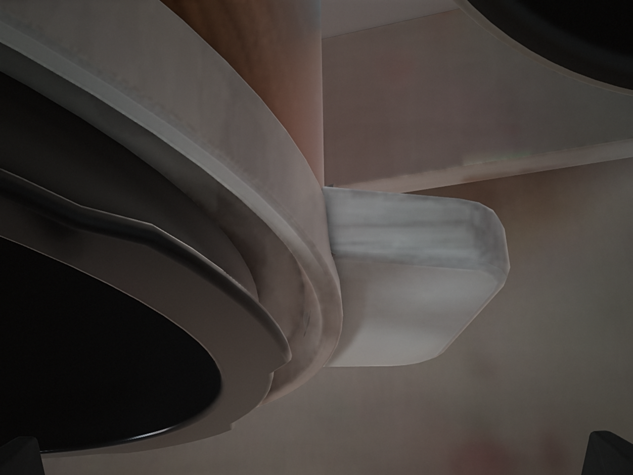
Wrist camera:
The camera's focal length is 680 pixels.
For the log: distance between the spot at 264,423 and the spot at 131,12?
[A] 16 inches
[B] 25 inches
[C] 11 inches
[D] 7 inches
[C]
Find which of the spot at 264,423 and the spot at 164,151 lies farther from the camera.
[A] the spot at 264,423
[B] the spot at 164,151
[A]
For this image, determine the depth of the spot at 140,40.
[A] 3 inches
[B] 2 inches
[A]
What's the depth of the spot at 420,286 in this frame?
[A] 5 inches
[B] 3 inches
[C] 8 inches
[A]
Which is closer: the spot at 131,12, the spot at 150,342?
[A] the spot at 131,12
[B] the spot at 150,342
[A]
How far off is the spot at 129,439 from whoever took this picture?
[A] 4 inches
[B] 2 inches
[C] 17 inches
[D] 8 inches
[D]
